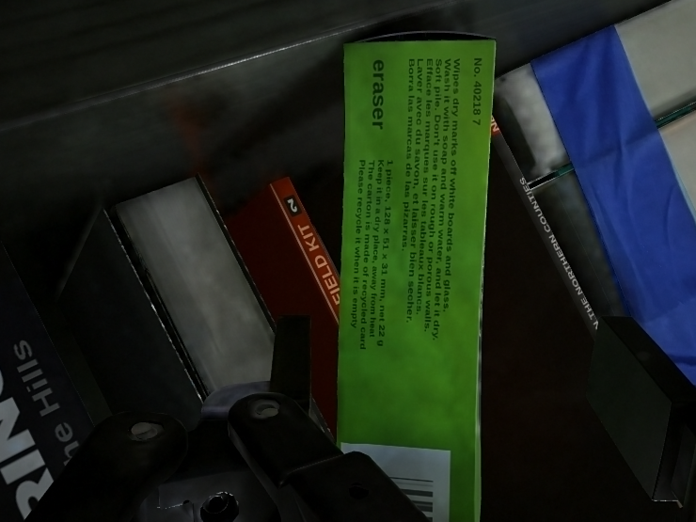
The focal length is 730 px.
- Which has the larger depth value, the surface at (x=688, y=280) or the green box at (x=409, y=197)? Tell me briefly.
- Probably the surface at (x=688, y=280).
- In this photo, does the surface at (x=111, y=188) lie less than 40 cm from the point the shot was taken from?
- yes
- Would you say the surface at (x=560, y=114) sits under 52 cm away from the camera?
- yes
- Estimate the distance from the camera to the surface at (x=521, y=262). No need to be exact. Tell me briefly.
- Approximately 32 cm.
